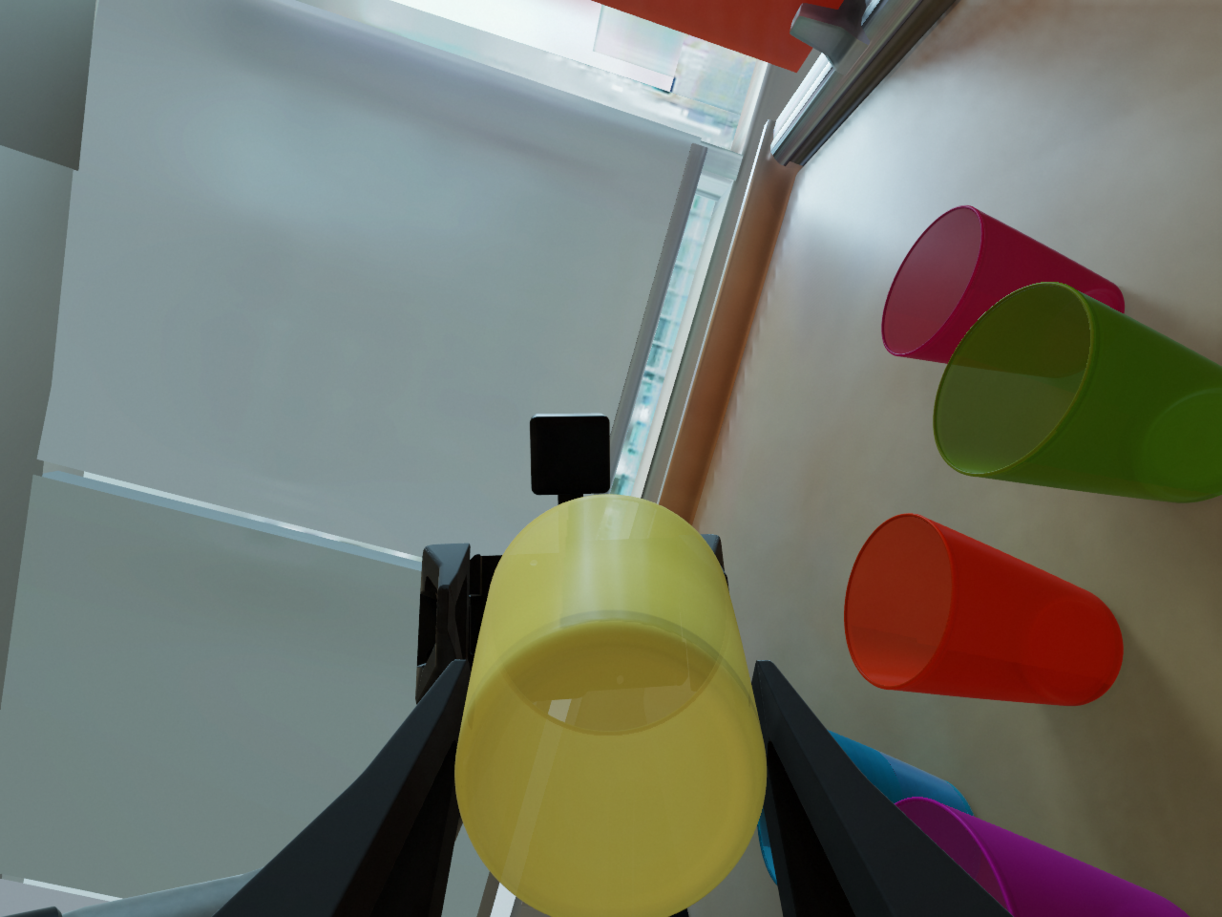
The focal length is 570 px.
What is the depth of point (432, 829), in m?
0.105
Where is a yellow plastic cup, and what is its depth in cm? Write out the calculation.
Location: (613, 797)
Edges: (464, 705), (755, 705)
Size in the image = 755 - 464 = 291 px
Physical size ≈ 4.8 cm
Depth = focal length * physical size / size in the image = 570 * 4.8 / 291 = 9.4 cm
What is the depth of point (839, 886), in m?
0.100
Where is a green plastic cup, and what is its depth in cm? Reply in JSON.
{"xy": [1053, 348], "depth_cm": 24.5}
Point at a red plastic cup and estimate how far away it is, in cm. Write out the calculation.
Location: (1011, 631)
Edges: (951, 696), (1013, 556)
Size in the image = sqrt((1013 - 951)^2 + (696 - 556)^2) = 153 px
Physical size ≈ 6.3 cm
Depth = focal length * physical size / size in the image = 570 * 6.3 / 153 = 23.5 cm
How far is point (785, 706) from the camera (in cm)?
10.4
